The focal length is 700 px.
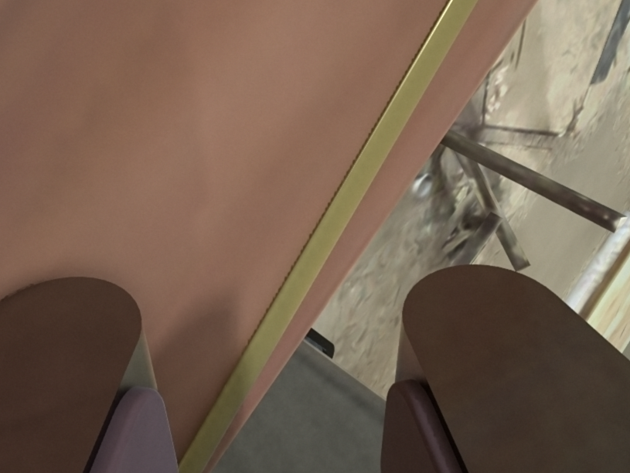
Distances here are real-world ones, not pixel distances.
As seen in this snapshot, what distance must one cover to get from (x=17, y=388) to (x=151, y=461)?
0.02m

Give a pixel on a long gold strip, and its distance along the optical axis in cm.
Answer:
[229,409], 14.5 cm

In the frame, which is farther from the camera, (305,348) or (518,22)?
(305,348)

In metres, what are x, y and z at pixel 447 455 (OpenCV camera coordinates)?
(0.014, 0.023, 0.073)

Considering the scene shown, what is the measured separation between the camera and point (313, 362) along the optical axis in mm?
361

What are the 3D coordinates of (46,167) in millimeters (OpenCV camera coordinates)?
(-34, -9, 86)

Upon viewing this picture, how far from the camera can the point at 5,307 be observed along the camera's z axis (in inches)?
3.45

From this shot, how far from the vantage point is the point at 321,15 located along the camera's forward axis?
112 mm

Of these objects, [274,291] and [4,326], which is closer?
[4,326]

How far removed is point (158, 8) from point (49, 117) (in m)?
0.02

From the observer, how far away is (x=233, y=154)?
11.2cm

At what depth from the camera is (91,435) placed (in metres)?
0.07

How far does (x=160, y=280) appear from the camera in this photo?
0.11 m

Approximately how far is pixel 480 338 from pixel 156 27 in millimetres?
56

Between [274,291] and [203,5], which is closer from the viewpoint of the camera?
[203,5]

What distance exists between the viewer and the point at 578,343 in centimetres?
8.3

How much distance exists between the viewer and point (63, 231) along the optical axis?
0.303 ft

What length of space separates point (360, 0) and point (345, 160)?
0.104 ft
